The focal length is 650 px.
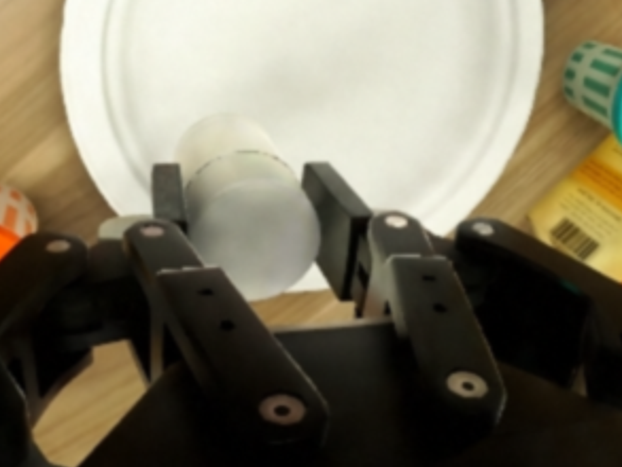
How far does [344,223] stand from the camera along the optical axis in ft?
0.48

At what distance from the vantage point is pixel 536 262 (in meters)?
0.12

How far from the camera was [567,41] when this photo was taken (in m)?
0.32

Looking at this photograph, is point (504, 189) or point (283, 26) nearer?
point (283, 26)

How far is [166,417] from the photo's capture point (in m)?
0.08

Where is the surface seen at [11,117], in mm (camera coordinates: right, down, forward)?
(-126, -47, 249)

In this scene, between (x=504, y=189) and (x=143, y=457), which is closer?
(x=143, y=457)

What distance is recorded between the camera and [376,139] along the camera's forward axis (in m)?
0.30

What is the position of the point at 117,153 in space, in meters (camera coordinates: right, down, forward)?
(-0.077, -0.031, 0.249)

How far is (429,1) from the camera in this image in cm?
28.0

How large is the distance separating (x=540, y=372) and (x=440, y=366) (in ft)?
0.17

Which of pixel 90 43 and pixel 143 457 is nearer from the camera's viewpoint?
pixel 143 457

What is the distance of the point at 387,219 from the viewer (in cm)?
13.7

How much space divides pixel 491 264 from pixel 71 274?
0.08 metres

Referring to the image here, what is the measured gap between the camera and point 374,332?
0.11 m

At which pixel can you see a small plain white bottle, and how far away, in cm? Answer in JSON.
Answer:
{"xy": [243, 132], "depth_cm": 17.7}

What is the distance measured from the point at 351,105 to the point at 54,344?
20.5 cm
